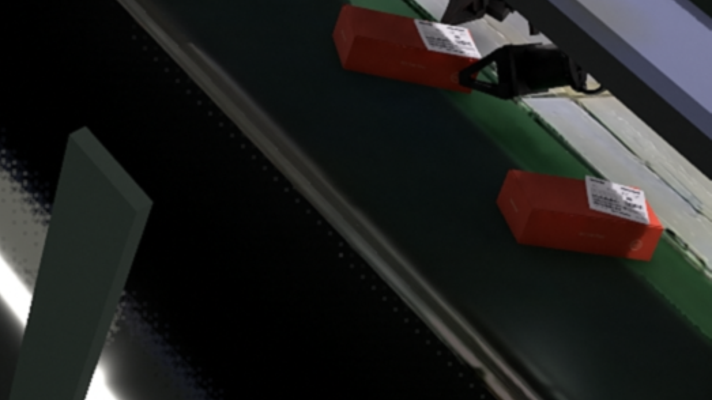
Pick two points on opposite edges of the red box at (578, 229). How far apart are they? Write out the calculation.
True span ≈ 19.9 cm
Opposite edges: (497, 199), (650, 257)
Apparent span = sqrt((650 - 497)^2 + (257 - 199)^2) = 164 px
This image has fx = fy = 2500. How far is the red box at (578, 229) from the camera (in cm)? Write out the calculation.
Distance = focal length * true span / apparent span = 2500 * 19.9 / 164 = 303.4 cm
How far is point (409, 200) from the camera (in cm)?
300.2
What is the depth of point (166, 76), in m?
3.063
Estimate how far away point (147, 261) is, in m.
2.691
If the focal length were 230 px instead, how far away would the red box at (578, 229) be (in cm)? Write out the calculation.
Distance = focal length * true span / apparent span = 230 * 19.9 / 164 = 27.9 cm
